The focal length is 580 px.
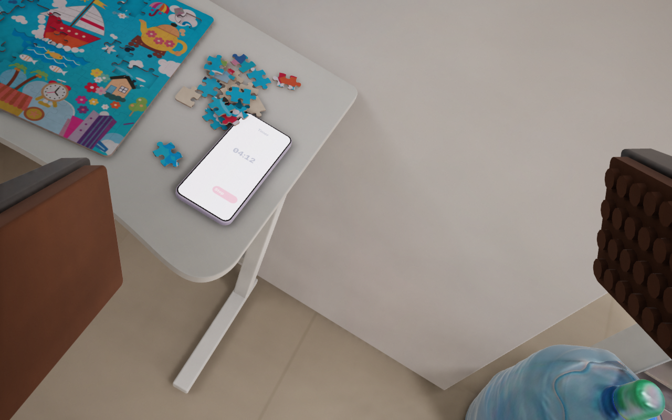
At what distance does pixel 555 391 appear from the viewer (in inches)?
47.02

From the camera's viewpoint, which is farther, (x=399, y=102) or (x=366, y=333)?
(x=366, y=333)

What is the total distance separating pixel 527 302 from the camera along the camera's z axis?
1096 millimetres

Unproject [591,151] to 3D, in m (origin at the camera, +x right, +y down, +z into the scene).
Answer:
(0.350, -0.080, 0.795)

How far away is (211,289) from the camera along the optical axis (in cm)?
149.0

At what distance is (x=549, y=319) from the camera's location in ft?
3.614

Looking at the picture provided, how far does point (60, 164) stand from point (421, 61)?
778 mm

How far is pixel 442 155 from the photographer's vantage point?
3.041 ft

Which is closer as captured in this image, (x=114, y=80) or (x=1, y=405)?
(x=1, y=405)

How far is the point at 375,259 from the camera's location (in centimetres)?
123.0

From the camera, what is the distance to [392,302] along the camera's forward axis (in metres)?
1.321

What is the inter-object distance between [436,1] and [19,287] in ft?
2.459

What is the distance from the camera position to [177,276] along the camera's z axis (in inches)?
58.39

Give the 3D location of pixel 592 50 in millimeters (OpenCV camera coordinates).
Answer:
(306, -191, 694)

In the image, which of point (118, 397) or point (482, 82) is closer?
point (482, 82)

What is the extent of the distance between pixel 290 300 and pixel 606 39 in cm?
105.4

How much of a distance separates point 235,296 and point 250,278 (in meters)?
0.122
